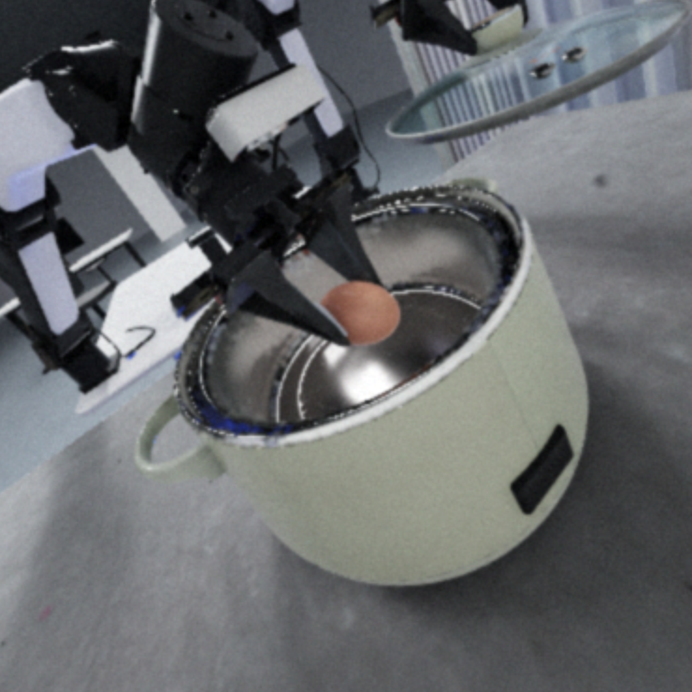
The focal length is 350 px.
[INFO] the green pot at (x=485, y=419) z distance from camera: 0.159 m.
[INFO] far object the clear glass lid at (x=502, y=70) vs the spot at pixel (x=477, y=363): The clear glass lid at (x=502, y=70).
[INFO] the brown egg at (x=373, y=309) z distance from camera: 0.215 m.
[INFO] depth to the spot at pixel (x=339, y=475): 0.159 m.
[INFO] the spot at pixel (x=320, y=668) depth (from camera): 0.233 m.
